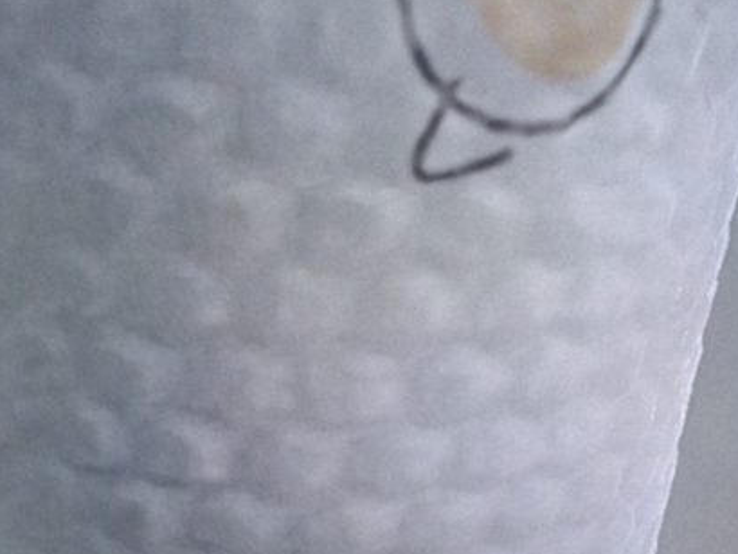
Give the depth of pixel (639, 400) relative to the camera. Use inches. 2.4 in from the camera.
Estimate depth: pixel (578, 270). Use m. Its depth is about 0.053 m.
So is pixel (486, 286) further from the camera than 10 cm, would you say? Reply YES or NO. NO
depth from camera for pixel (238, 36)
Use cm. Its depth is about 4.4 cm.
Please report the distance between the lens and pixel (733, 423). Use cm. Approximately 29.2 cm.
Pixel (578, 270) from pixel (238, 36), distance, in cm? My estimate is 2.6 cm.
